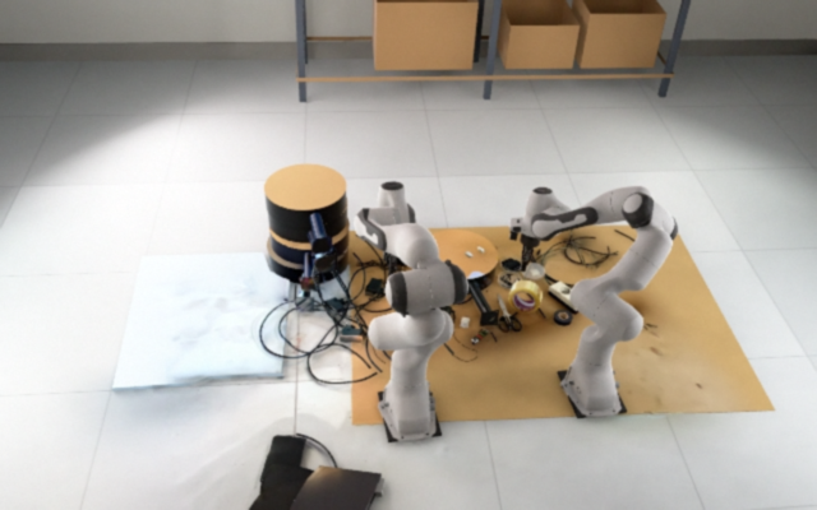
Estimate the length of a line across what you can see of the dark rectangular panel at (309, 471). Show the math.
Real span ≈ 32.8 cm
Edges: (262, 471), (372, 471)
Span in pixels = 372 − 262 = 110 px
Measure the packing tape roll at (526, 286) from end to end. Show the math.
Real span ≈ 12.8 cm
Edges: (520, 312), (530, 280)
Span in pixels = √((530 − 520)² + (312 − 280)²) = 34 px
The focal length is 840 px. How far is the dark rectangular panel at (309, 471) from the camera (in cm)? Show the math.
Distance = focal length × real span / span in pixels = 840 × 32.8 / 110 = 250.5 cm
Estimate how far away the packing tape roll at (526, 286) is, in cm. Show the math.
Distance = focal length × real span / span in pixels = 840 × 12.8 / 34 = 316.2 cm
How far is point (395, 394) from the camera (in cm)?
262.1
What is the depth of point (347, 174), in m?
3.770
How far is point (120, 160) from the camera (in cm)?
377.9
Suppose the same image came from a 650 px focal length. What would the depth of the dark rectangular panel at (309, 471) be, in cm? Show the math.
Distance = focal length × real span / span in pixels = 650 × 32.8 / 110 = 193.8 cm
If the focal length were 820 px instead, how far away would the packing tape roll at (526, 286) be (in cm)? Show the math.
Distance = focal length × real span / span in pixels = 820 × 12.8 / 34 = 308.7 cm
